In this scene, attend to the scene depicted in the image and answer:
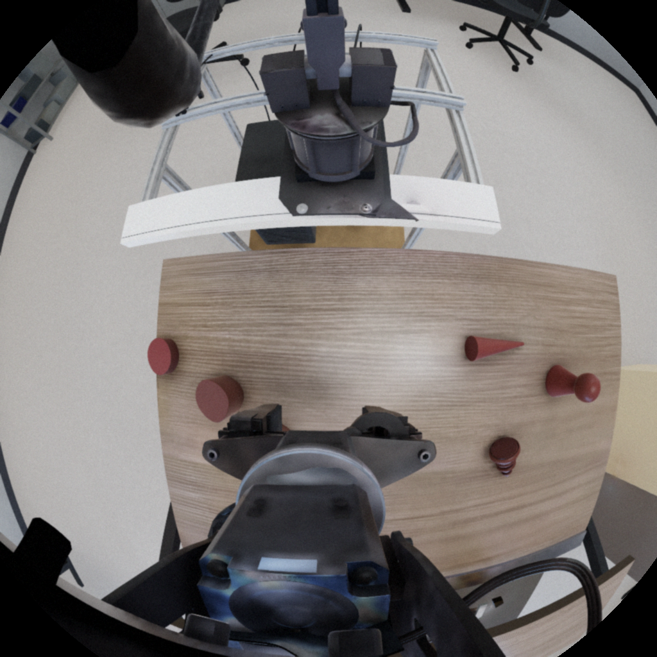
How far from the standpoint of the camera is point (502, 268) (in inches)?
10.16

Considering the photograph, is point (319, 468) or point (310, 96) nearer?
point (319, 468)

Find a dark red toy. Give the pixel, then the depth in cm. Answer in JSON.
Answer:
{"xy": [502, 449], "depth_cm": 22.8}

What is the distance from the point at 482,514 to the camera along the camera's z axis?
0.794 feet

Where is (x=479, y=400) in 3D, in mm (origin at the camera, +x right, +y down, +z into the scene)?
(158, 75, 252)

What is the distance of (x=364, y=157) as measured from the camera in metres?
0.246

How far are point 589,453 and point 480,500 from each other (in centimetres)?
19.0

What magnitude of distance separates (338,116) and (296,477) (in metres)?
0.247

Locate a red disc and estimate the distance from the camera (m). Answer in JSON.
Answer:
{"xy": [159, 358], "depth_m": 0.258}

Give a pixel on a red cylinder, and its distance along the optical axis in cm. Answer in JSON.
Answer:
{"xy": [230, 393], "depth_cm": 23.6}

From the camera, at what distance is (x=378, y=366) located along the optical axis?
10.26 inches

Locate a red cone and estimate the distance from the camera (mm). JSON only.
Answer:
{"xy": [486, 346], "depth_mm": 234}

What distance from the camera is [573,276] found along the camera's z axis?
251mm

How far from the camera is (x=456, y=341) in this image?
257mm

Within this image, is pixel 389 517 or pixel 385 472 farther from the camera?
pixel 389 517

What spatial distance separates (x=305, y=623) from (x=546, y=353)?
1.119 ft

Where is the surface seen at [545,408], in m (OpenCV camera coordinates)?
(0.256, 0.094, 0.245)

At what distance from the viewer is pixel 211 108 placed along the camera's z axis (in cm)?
30.8

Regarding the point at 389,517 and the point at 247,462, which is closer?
the point at 247,462

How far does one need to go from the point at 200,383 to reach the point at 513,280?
340mm

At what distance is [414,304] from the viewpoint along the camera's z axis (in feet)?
0.859
